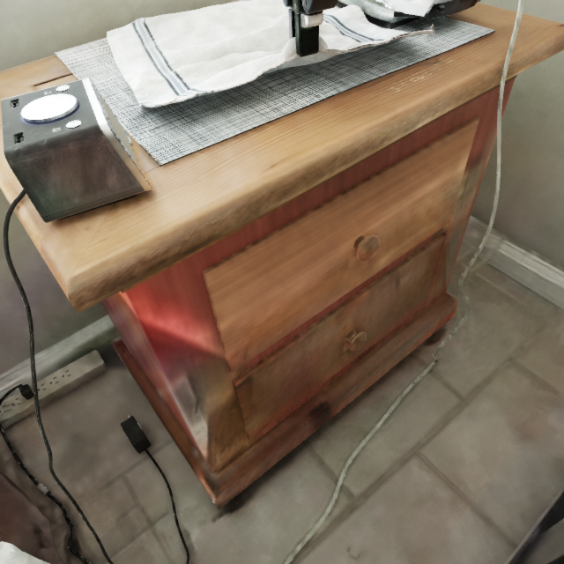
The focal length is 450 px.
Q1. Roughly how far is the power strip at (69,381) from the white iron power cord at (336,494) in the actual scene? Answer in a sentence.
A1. distance from the power strip at (69,381) to the white iron power cord at (336,494) is roughly 0.587 m

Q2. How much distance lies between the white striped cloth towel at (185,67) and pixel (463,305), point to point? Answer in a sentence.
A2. The real-world distance between the white striped cloth towel at (185,67) and pixel (463,305) is approximately 0.821 m.

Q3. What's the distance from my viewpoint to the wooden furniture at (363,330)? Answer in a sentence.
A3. From the viewpoint of this photo, the wooden furniture at (363,330) is 0.753 m away.

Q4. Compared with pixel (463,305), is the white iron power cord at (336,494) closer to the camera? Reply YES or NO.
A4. YES.

